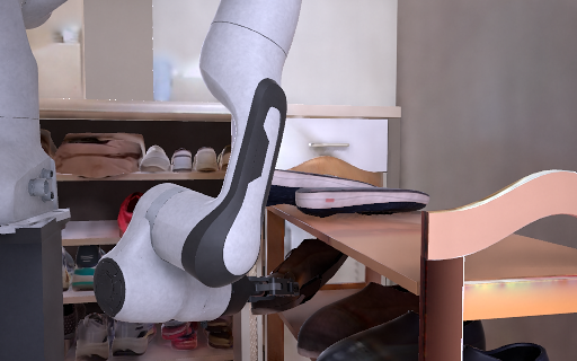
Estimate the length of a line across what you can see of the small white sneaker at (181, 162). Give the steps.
Actual span ≈ 6.2 cm
Opposite edges: (180, 148), (182, 171)
Span in the image = √((182 − 180)² + (171 − 148)²) = 23 px
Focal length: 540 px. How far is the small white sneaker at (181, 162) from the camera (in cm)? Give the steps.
Distance = focal length × actual span / span in the image = 540 × 6.2 / 23 = 145.6 cm
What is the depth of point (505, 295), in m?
0.462
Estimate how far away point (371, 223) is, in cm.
80.5
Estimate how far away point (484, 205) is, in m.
0.449
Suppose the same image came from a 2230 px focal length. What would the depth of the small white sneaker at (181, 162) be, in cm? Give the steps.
Distance = focal length × actual span / span in the image = 2230 × 6.2 / 23 = 601.1 cm
